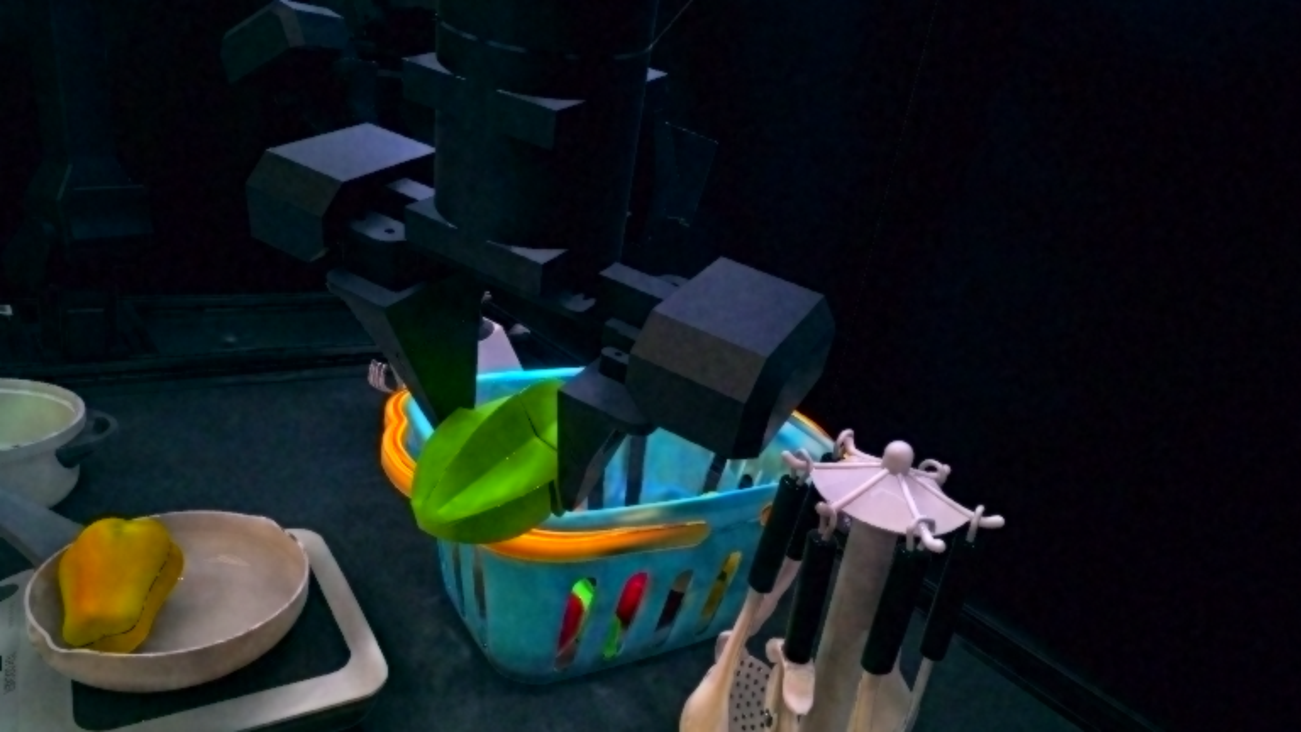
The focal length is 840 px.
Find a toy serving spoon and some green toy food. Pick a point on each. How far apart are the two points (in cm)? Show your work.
Toy serving spoon: at (783, 514), depth ≈ 33.5 cm
Green toy food: at (502, 456), depth ≈ 28.0 cm
Offset in the image plane ≈ 10.7 cm
Depth offset = 33.5 - 28.0 = 5.5 cm
Distance = √(offset in the image plane² + depth offset²) = √(10.7² + 5.5²) = 12.0 cm
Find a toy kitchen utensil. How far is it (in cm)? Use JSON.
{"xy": [939, 621], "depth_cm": 32.1}
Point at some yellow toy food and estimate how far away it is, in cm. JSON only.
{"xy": [170, 578], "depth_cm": 40.5}
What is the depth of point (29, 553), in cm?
40.7
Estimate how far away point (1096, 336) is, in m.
0.50
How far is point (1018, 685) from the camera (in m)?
0.54
